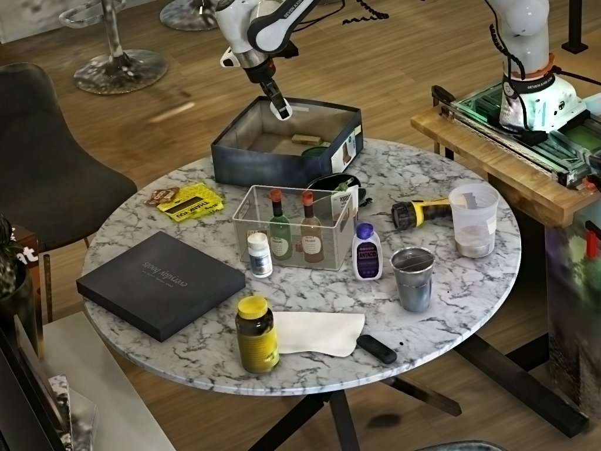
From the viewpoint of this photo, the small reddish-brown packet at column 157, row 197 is 11.2 ft away.
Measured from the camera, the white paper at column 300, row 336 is 9.4 ft away.
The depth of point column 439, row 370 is 12.6 ft.
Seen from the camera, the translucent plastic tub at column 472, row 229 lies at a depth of 9.9 ft.
